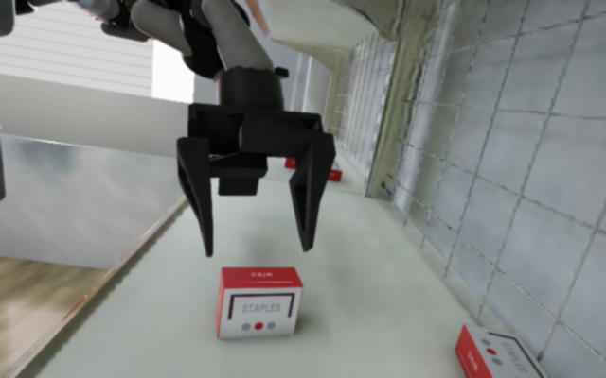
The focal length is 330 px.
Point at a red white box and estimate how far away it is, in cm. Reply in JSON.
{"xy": [271, 313], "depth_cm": 22.4}
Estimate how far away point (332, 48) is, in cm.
138.4
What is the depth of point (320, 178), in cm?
25.0
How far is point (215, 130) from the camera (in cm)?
26.0
